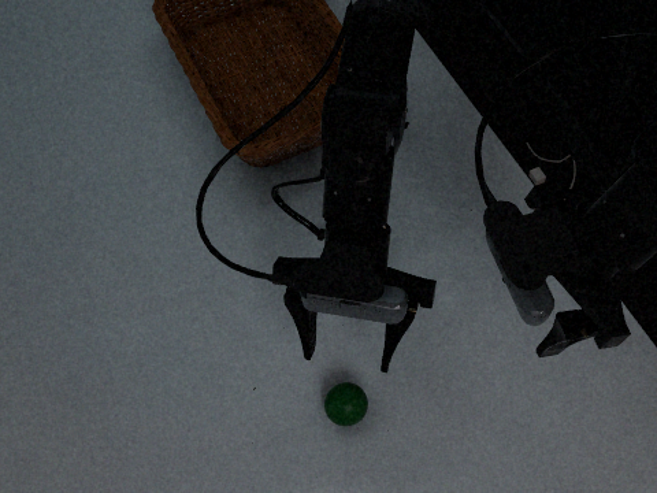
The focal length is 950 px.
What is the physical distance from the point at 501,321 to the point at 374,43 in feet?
1.177

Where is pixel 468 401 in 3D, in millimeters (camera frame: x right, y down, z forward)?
(140, 155, 944)

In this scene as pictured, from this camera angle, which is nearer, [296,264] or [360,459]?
[296,264]

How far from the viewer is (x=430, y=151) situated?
111.8 cm

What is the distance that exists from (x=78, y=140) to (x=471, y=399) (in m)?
0.565

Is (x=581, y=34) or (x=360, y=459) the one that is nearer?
(x=360, y=459)

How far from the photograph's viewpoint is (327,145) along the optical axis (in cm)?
78.1

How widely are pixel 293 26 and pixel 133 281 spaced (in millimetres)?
405

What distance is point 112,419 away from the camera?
0.960 m

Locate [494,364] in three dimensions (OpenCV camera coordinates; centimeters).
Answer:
(16.9, 12.0, 96.4)

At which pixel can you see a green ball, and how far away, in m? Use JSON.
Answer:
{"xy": [346, 396], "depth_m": 0.910}

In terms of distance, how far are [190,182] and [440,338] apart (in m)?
0.348

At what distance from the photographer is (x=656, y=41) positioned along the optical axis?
95.0 centimetres

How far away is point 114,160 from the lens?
1.139 meters

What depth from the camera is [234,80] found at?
46.64 inches

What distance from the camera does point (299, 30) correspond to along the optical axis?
1222 mm

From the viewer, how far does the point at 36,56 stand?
124.0cm

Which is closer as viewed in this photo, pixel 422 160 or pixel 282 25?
pixel 422 160
